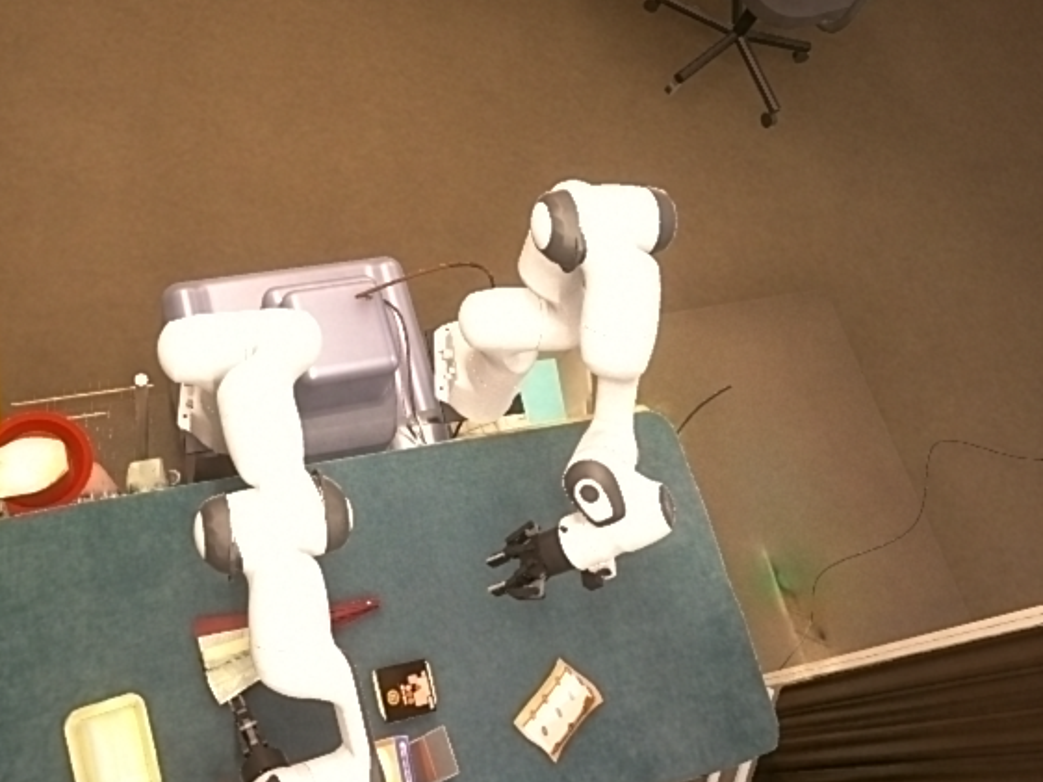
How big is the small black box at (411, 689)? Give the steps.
Physical size ≈ 9.6 cm
Edges: (378, 697), (432, 684)
Apparent size = √((432 − 378)² + (697 − 684)²) = 56 px
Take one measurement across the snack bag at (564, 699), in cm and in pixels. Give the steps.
Physical size ≈ 14.7 cm
Edges: (533, 740), (582, 677)
Apparent size = √((582 − 533)² + (740 − 677)²) = 80 px
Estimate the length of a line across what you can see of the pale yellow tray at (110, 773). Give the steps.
Physical size ≈ 12.4 cm
Edges: (74, 772), (155, 754)
Apparent size = √((155 − 74)² + (772 − 754)²) = 83 px
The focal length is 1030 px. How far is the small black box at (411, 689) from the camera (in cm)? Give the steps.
Depth = focal length × physical size / apparent size = 1030 × 9.6 / 56 = 176.6 cm
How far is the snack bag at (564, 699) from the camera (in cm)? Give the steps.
Depth = focal length × physical size / apparent size = 1030 × 14.7 / 80 = 189.3 cm
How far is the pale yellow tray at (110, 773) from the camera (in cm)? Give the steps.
Depth = focal length × physical size / apparent size = 1030 × 12.4 / 83 = 153.9 cm
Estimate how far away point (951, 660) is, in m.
1.964
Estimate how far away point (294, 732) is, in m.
1.748
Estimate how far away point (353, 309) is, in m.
2.069
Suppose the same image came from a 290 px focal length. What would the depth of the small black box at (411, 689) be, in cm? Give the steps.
Depth = focal length × physical size / apparent size = 290 × 9.6 / 56 = 49.7 cm
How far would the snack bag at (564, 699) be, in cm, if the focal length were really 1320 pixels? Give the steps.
Depth = focal length × physical size / apparent size = 1320 × 14.7 / 80 = 242.6 cm
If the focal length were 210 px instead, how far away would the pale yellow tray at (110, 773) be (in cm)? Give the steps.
Depth = focal length × physical size / apparent size = 210 × 12.4 / 83 = 31.4 cm
